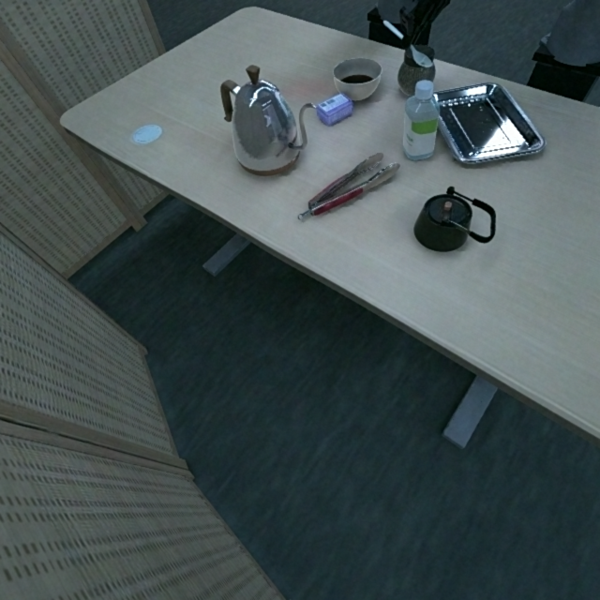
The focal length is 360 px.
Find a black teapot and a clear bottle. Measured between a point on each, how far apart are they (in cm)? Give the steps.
Black teapot: pixel (447, 241), depth ≈ 62.4 cm
Clear bottle: pixel (425, 142), depth ≈ 73.6 cm
Gap in the image plane ≈ 22.1 cm
Depth gap = 73.6 − 62.4 = 11.2 cm
Straight-line distance = √(gap in the image plane² + depth gap²) = √(22.1² + 11.2²) = 24.8 cm
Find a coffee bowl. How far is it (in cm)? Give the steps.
Pixel: (364, 73)
Edges: (333, 79), (380, 79)
Size in the image = 380 − 333 = 47 px
True size ≈ 11.1 cm
Distance = focal length × true size ÷ size in the image = 360 × 11.1 ÷ 47 = 85.0 cm
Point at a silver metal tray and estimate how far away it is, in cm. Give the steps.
Pixel: (466, 111)
Edges: (438, 129), (526, 115)
Size in the image = √((526 − 438)² + (129 − 115)²) = 89 px
True size ≈ 19.4 cm
Distance = focal length × true size ÷ size in the image = 360 × 19.4 ÷ 89 = 78.5 cm
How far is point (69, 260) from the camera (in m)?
1.53
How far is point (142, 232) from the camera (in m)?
1.73
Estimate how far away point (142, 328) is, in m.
1.46
